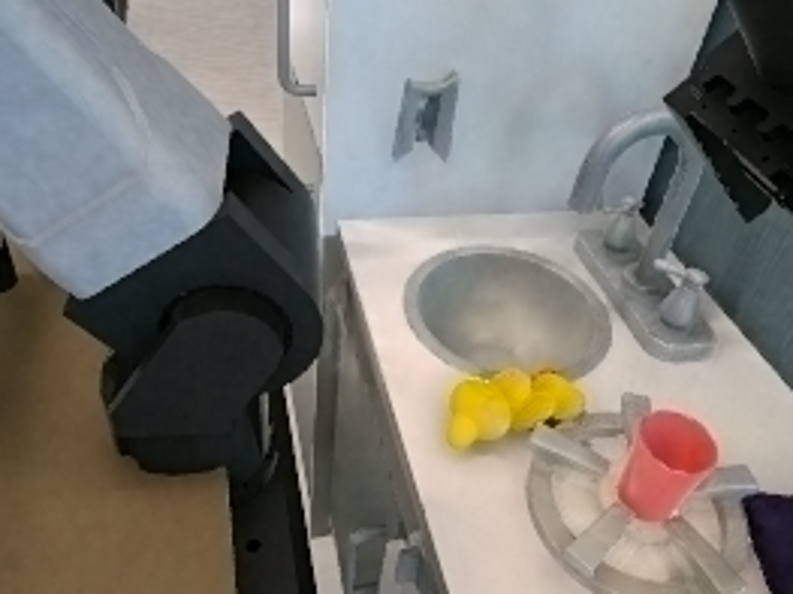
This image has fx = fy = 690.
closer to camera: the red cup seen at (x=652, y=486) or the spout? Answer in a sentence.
It's the red cup.
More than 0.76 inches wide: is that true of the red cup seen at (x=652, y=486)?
Yes
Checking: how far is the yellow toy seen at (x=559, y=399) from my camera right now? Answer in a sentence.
The yellow toy seen at (x=559, y=399) sits about 17.1 inches away.
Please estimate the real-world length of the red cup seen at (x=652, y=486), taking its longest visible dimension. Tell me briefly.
Around 2.4 inches long.
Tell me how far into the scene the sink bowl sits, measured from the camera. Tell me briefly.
Depth: 23.2 inches.
